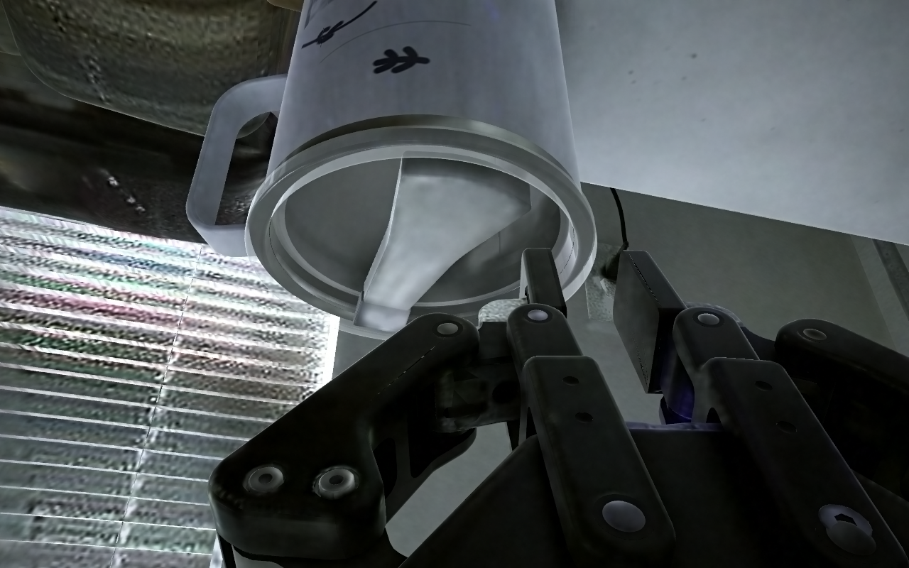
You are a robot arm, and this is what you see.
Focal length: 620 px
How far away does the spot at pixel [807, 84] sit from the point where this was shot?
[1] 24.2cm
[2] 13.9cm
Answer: 1
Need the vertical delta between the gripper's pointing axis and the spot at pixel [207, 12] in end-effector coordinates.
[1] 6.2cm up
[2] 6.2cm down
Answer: 1
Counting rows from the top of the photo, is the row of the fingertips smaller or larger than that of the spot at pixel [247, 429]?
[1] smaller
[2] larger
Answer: 1
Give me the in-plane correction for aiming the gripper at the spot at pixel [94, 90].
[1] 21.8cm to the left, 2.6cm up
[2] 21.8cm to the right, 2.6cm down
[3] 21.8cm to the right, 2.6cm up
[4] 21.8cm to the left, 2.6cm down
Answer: 1
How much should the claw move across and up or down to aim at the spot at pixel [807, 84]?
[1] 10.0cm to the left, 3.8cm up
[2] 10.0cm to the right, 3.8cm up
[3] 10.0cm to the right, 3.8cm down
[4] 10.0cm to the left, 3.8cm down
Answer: 2
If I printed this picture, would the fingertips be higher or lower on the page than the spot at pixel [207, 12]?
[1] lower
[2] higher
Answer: 1
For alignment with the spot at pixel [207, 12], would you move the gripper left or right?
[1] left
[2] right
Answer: 1
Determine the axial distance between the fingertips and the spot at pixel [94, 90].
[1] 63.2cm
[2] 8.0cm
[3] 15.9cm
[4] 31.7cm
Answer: 3
